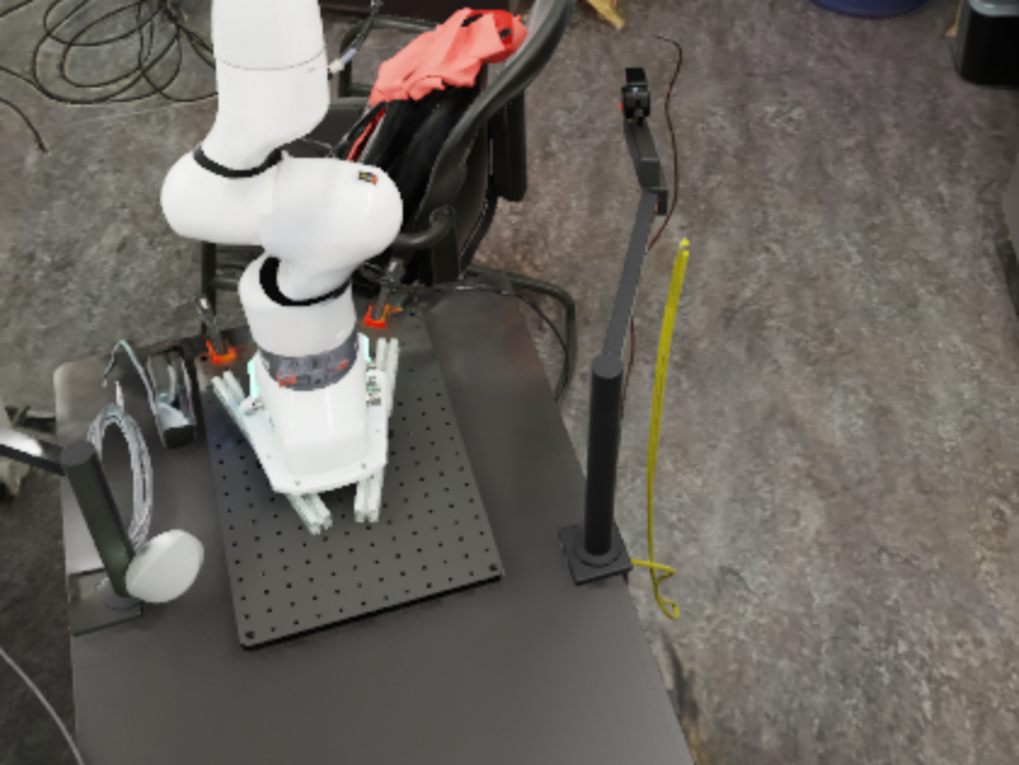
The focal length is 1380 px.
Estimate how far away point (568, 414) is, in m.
2.786
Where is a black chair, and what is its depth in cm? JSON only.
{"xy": [467, 193], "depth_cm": 252.0}
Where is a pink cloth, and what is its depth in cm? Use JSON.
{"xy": [462, 61], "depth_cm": 215.0}
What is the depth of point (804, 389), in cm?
289.0
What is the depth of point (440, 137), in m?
2.169
